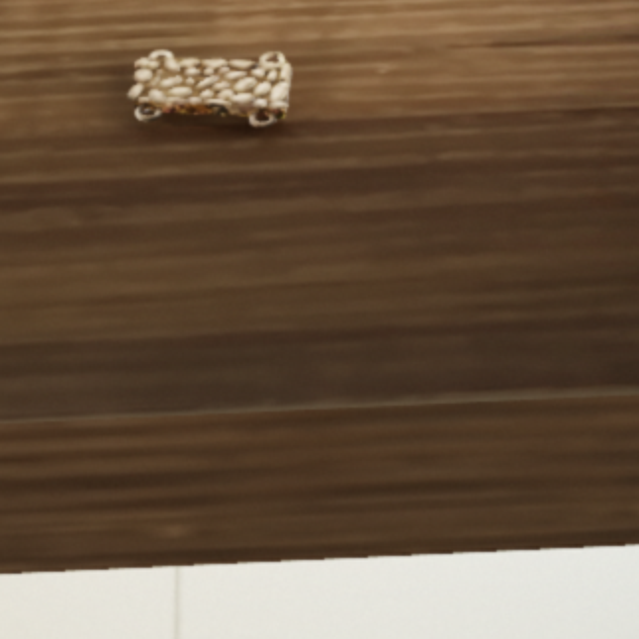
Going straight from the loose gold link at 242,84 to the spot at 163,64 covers 16 mm.
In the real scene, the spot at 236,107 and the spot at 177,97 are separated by 11 mm, point to point.
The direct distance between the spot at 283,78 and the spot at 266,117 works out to 9 mm.
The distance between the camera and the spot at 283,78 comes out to 318 mm.
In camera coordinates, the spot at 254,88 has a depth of 317 mm.
